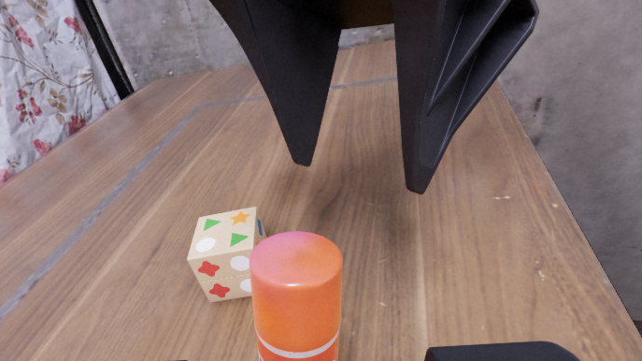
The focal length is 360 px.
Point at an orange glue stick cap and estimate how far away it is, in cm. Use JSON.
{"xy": [300, 292], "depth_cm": 9.3}
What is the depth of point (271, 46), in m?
0.172
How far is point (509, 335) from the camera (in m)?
0.212
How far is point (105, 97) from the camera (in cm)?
82.8
